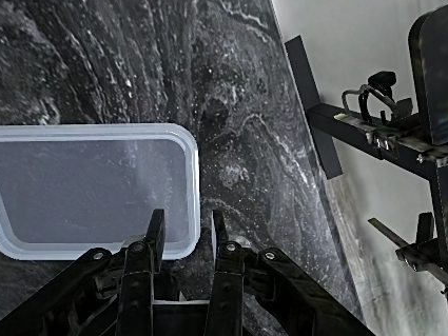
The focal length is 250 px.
- vertical end effector jog to pixel (x=230, y=2) in wrist frame (millimetres): up 151
- pixel (x=230, y=2) ahead of fingertips along the tool axis (millimetres): 83
- pixel (x=230, y=2) L/R of the fingertips: right
